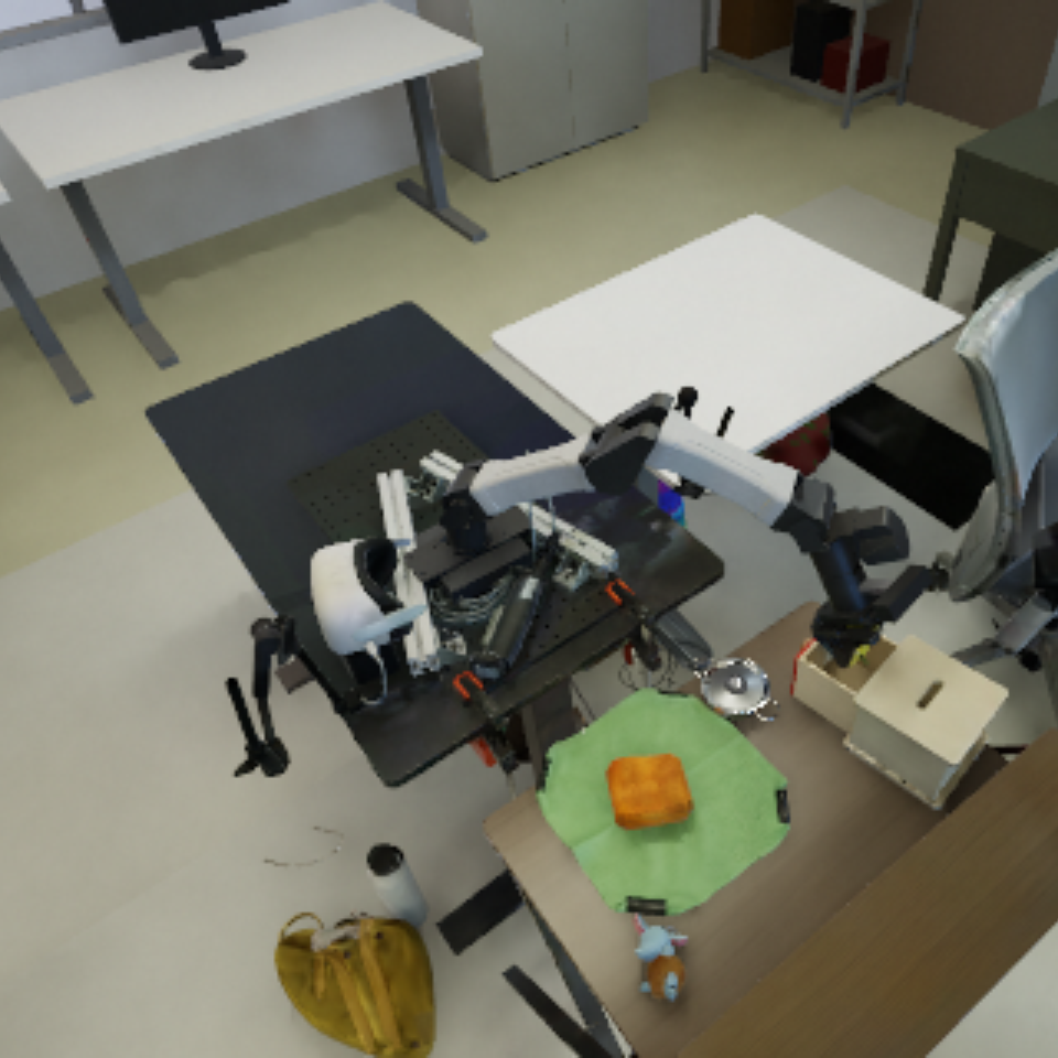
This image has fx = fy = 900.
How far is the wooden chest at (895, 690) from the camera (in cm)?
124.4
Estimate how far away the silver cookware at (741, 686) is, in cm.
129.7
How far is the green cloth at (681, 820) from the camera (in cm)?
126.6
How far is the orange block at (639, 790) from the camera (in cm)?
117.0
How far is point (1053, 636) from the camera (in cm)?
201.0
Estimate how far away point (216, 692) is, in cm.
221.3
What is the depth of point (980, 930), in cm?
96.5
